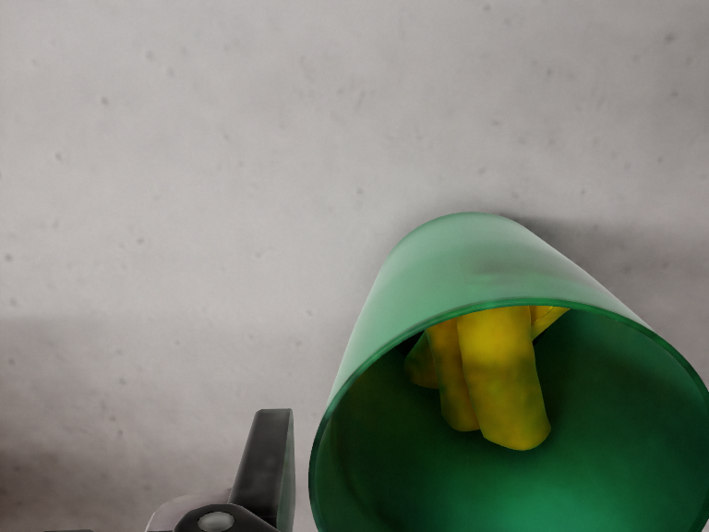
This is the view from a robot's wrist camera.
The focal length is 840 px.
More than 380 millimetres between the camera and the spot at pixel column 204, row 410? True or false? False.
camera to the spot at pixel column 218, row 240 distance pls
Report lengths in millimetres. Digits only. 227
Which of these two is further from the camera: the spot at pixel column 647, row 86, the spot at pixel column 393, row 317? spot at pixel column 647, row 86
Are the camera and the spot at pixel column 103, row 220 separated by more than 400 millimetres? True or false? False.
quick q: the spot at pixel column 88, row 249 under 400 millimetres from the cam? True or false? True.
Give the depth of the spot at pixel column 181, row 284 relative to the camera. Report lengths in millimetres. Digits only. 232
